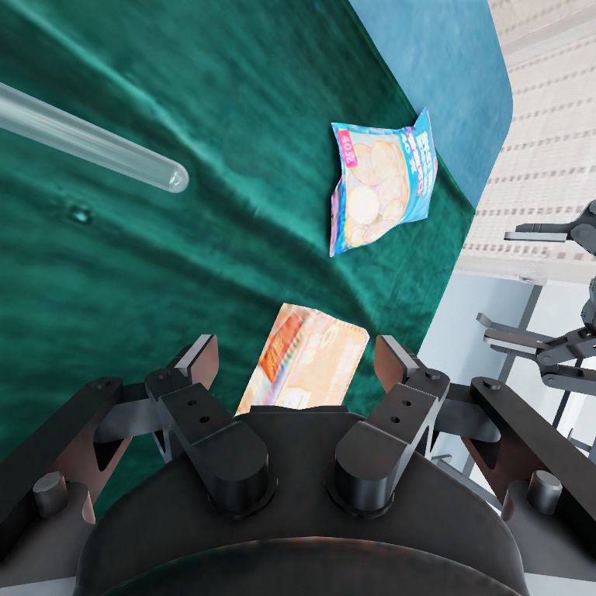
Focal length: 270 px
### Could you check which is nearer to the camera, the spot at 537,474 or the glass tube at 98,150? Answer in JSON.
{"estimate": "spot at 537,474"}

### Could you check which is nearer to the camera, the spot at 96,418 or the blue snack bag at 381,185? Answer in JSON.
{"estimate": "spot at 96,418"}

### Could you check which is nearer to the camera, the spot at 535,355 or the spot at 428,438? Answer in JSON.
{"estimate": "spot at 428,438"}

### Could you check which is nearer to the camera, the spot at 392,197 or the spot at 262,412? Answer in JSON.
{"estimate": "spot at 262,412"}

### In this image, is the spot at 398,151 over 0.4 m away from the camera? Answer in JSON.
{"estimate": false}

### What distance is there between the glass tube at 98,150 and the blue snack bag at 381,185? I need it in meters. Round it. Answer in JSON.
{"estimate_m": 0.22}

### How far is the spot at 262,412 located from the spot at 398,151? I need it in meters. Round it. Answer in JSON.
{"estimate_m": 0.28}

